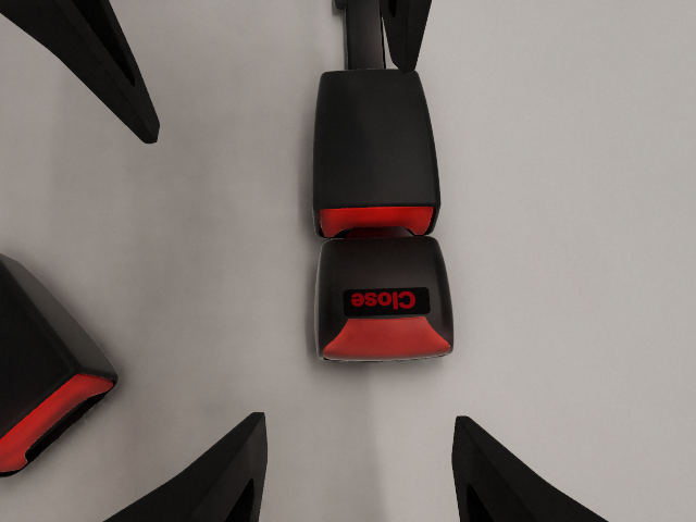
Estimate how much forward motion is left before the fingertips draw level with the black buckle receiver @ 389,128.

About 3.9 in

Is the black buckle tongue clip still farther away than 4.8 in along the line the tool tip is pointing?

No

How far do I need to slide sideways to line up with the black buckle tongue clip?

Right by 0.5 in

